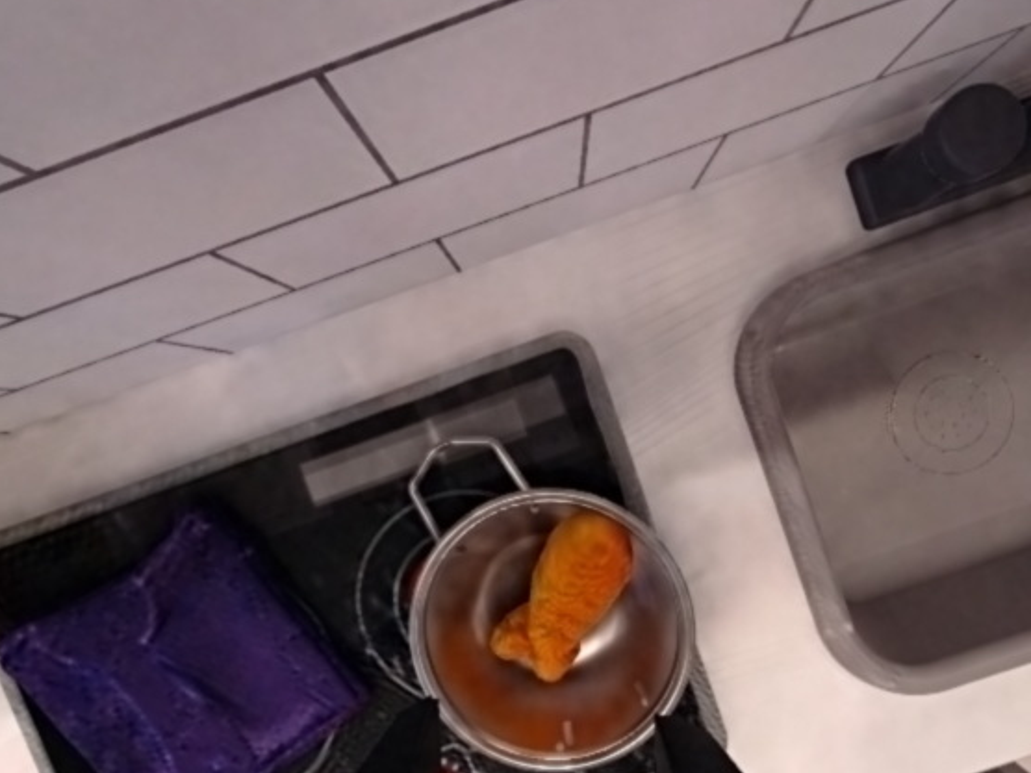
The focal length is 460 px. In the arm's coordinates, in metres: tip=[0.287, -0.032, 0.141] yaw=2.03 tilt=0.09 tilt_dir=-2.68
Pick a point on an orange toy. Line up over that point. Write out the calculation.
Orange toy: at (585, 586)
Where the gripper would land: (552, 633)
Gap right in the picture ≈ 0.011 m
Gap up in the picture ≈ 0.019 m
Picture right, in the arm's axes = (cos(yaw), sin(yaw)) = (cos(2.03), sin(2.03)) = (-0.443, 0.896)
Picture up, in the arm's axes = (-sin(yaw), cos(yaw)) = (-0.896, -0.443)
Move = gap right × picture right + gap up × picture up = 0.011 × (-0.443, 0.896) + 0.019 × (-0.896, -0.443) = (-0.022, 0.001) m
Goal = tip + move = (0.287, -0.032) + (-0.022, 0.001) = (0.265, -0.031) m
Distance to move = √((-0.022)² + 0.001²) = 0.022 m
Lined up already (within 0.02 m)? 0.022 ≥ 0.02, so no
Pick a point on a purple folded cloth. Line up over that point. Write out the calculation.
Purple folded cloth: at (165, 709)
Where the gripper would land: (552, 633)
Gap right in the picture ≈ -0.152 m
Gap up in the picture ≈ -0.041 m
Picture right, in the arm's axes = (cos(yaw), sin(yaw)) = (cos(2.03), sin(2.03)) = (-0.443, 0.896)
Picture up, in the arm's axes = (-sin(yaw), cos(yaw)) = (-0.896, -0.443)
Move = gap right × picture right + gap up × picture up = -0.152 × (-0.443, 0.896) + (-0.041) × (-0.896, -0.443) = (0.104, -0.118) m
Goal = tip + move = (0.287, -0.032) + (0.104, -0.118) = (0.391, -0.150) m
Distance to move = √(0.104² + (-0.118)²) = 0.157 m
Lined up already (within 0.02 m)? 0.157 ≥ 0.02, so no
